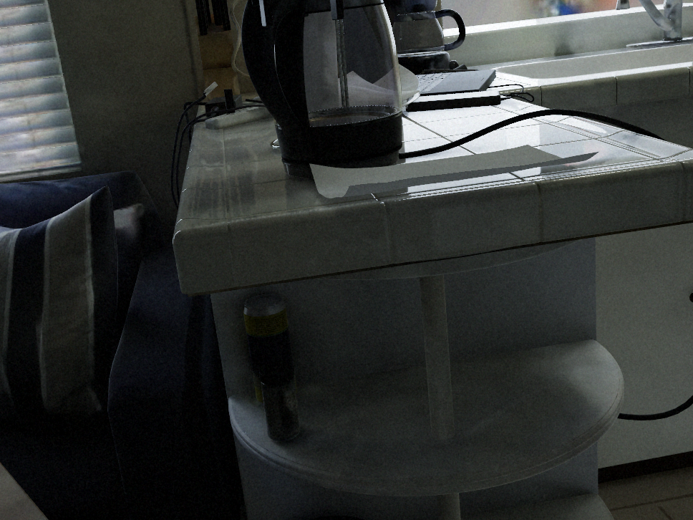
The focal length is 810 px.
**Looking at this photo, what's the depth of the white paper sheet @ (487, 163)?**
0.93 m.

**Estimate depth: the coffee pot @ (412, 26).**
1.91 m.

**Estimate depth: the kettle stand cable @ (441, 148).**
1.03 m.

